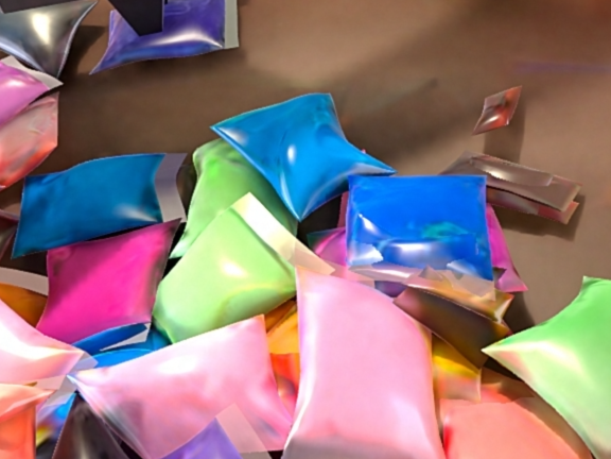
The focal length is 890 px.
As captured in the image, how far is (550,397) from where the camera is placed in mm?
273

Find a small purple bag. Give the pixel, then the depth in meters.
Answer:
(207, 19), 0.437 meters

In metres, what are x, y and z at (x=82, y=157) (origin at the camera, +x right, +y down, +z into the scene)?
(-0.106, -0.034, 0.419)

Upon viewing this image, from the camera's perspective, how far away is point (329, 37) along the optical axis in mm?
439

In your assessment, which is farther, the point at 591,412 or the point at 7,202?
the point at 7,202

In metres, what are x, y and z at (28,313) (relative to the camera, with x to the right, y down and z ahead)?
(-0.110, 0.034, 0.351)

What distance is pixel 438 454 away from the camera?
0.267 m

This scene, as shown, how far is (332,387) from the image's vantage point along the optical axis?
0.263 m

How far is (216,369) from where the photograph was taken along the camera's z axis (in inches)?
10.54

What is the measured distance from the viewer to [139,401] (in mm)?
265

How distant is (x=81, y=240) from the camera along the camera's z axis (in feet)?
1.220

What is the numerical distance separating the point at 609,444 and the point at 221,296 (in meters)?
0.135

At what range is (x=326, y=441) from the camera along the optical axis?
0.254 metres

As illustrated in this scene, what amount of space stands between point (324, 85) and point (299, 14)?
5.7cm

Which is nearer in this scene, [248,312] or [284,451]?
[284,451]

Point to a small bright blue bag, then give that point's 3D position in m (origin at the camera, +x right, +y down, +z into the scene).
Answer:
(294, 148), at (-0.004, -0.032, 0.349)

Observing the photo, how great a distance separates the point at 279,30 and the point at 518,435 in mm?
251

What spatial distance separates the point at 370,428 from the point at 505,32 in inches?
9.02

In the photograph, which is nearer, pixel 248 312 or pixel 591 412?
pixel 591 412
